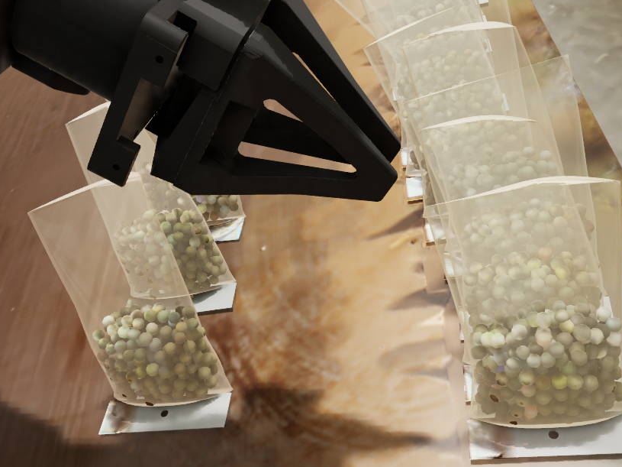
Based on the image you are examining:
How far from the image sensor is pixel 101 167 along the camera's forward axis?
23.1 cm

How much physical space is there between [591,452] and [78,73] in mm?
281

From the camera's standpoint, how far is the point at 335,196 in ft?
0.859

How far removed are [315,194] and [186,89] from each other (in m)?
0.069

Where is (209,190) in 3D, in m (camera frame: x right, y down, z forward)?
(-0.038, -0.016, 0.253)

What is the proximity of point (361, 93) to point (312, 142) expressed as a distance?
0.099ft

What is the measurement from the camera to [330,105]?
238 millimetres

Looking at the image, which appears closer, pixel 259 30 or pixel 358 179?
pixel 259 30

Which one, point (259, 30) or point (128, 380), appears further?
point (128, 380)

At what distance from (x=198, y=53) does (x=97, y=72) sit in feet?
0.147

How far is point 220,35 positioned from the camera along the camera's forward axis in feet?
0.695

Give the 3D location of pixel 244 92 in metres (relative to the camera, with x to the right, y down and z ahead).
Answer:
(-0.022, -0.047, 0.225)

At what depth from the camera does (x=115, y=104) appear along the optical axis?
0.215 metres

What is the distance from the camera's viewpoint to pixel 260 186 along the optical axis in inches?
10.07

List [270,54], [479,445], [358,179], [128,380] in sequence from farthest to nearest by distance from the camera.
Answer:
[128,380], [479,445], [358,179], [270,54]

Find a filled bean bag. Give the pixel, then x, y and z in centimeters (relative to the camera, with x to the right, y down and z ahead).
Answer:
(563,317), at (11.1, 3.7, 29.2)

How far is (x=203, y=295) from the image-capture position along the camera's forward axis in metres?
0.463

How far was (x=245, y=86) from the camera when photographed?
0.223 m
